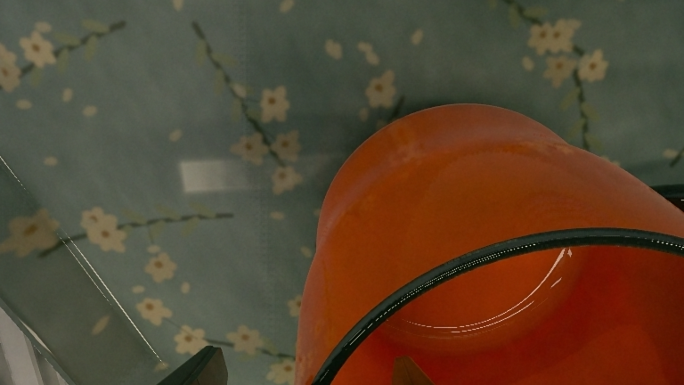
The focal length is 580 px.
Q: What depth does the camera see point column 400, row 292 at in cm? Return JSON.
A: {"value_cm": 8.0}
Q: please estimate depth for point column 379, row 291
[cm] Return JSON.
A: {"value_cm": 8.3}
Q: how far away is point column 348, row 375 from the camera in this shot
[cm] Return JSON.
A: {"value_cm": 14.7}
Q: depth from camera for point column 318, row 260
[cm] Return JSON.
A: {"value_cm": 11.6}
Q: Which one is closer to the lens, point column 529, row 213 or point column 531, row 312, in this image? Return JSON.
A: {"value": "point column 529, row 213"}
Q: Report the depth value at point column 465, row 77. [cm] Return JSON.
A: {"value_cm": 16.0}
